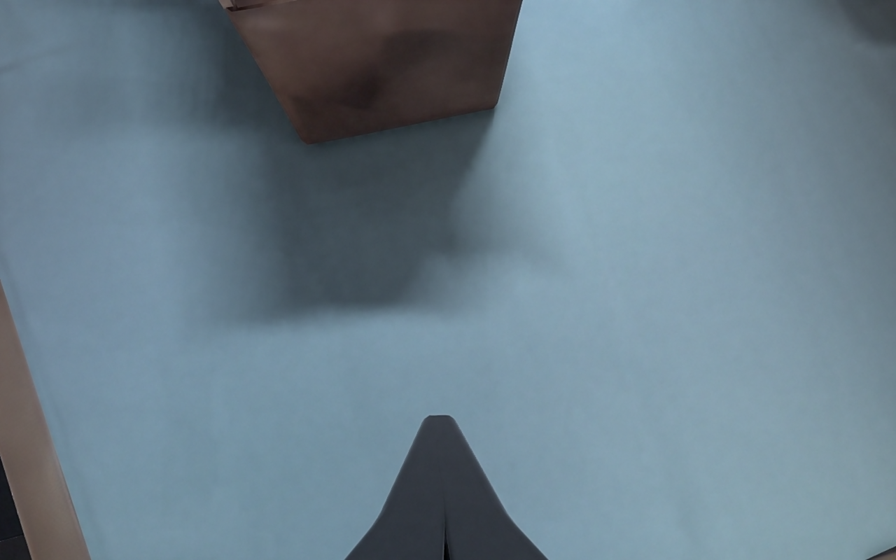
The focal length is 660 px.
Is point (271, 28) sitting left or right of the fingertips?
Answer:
left
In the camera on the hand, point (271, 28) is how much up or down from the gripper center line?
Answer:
up: 35 millimetres
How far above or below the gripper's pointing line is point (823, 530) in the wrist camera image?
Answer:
down: 211 millimetres
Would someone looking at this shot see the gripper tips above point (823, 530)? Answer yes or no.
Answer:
yes
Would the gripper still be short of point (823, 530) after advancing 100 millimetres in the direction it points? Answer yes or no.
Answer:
yes
